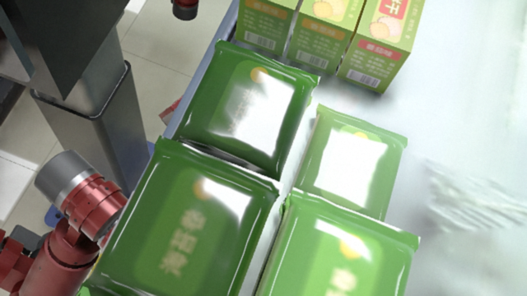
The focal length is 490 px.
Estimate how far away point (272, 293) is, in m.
0.255
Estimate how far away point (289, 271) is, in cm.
26.0
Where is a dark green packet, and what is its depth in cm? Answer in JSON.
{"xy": [164, 208], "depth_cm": 26.4}
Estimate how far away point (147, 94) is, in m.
1.964
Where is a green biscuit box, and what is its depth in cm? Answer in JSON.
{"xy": [319, 19], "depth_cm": 38.3}
